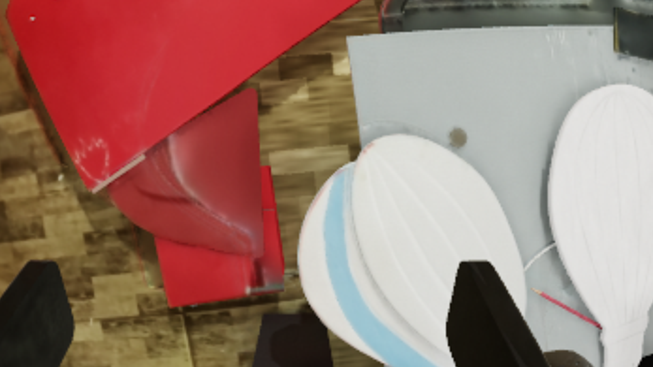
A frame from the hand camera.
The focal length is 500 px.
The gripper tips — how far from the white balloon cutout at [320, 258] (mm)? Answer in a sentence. From the fingertips, the distance to the white balloon cutout at [320, 258] comes to 445 millimeters.
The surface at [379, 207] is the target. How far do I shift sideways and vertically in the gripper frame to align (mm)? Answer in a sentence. The alignment correction needed for the surface at [379, 207] in the end effector's frame is 104 millimeters right and 184 millimeters down.
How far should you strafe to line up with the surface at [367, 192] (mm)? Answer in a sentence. The side-to-side move that centers the gripper on the surface at [367, 192] is 91 millimeters right.
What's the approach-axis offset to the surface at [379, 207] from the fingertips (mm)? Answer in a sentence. Depth-wise, along the approach, the surface at [379, 207] lies in front of the fingers by 383 millimeters.
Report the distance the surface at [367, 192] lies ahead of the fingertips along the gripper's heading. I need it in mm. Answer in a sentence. Looking down the gripper's axis, the fingertips are behind the surface at [367, 192] by 389 millimeters.
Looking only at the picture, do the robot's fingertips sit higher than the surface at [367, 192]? No.
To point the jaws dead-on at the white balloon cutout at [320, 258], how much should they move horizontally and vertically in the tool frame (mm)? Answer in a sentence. Aligning the claw with the white balloon cutout at [320, 258] in gripper coordinates takes 41 millimeters right and 242 millimeters down.
